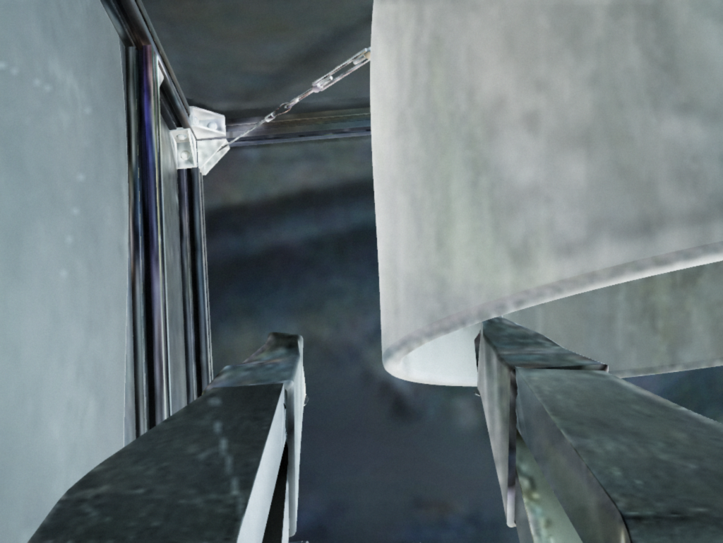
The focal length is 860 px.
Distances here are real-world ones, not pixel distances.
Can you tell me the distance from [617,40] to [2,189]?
0.329 m

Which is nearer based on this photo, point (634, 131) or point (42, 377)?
point (634, 131)

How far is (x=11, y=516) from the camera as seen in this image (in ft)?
1.154

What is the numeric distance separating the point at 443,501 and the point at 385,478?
59mm

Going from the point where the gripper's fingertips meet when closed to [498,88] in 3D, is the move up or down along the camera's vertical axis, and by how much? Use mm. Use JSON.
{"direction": "up", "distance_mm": 36}

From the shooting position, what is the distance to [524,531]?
0.407 feet

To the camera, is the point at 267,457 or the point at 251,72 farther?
the point at 251,72

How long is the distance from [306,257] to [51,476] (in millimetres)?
433

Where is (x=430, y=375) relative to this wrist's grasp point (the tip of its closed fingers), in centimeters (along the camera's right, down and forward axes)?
(0.9, 1.0, 2.1)

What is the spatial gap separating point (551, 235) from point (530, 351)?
1.16 inches

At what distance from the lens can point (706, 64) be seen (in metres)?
0.100

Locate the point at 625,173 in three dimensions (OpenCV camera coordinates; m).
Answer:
(0.031, -0.012, 0.102)

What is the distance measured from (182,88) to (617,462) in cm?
72.3

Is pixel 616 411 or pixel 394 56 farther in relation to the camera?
pixel 394 56

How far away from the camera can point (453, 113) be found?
0.123m

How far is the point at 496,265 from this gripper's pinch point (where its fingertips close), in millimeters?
46

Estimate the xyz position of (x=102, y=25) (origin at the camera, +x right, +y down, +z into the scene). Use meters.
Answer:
(-0.171, -0.162, 0.570)

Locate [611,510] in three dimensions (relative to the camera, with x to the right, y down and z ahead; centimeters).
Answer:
(2.3, 2.2, 8.1)

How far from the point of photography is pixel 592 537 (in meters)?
0.089

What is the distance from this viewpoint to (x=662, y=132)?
10.0 centimetres

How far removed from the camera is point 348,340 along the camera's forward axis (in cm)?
79.3

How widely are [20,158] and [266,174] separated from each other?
0.431 metres

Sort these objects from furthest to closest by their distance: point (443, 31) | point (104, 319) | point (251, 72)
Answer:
point (251, 72) → point (104, 319) → point (443, 31)

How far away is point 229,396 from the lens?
0.390 feet

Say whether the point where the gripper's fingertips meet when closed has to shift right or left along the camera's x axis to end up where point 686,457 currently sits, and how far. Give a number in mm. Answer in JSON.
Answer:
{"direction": "right", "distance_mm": 29}

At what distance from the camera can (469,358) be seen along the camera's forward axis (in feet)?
0.621

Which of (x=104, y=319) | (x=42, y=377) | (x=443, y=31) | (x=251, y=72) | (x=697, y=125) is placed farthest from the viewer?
(x=251, y=72)
